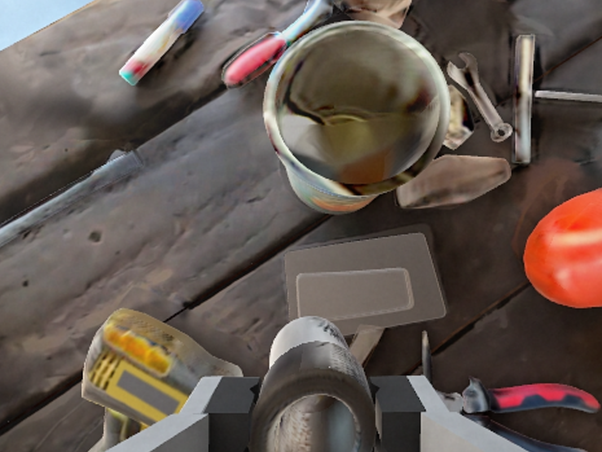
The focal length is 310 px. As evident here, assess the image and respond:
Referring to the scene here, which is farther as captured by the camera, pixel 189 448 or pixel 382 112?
pixel 382 112

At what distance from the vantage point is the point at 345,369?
74 millimetres

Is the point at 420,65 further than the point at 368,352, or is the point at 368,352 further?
the point at 368,352

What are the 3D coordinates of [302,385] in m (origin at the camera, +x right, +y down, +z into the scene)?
(0.001, 0.034, 0.070)

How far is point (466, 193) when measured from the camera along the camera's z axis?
0.913 feet

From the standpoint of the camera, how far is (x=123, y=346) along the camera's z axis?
25.1 cm

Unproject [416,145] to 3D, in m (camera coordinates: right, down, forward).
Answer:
(0.080, -0.056, 0.206)

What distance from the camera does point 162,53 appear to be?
325 mm

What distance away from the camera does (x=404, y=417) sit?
0.07 metres

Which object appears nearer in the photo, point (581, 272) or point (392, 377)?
point (392, 377)

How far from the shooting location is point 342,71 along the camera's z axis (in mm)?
227

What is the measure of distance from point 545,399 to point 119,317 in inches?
14.20

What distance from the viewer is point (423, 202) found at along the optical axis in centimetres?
28.0

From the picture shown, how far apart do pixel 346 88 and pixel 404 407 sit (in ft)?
0.78

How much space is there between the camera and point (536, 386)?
0.886 feet

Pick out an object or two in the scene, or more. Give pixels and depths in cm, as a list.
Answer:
- red handled scraper (237,69): 29.9 cm
- flat steel file (56,202): 31.6 cm
- socket (329,412): 9.4 cm
- plastic packaging (313,277): 28.6 cm
- cup (337,121): 31.0 cm

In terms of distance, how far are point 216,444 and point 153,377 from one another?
0.679 ft

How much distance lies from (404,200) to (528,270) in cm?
12.2
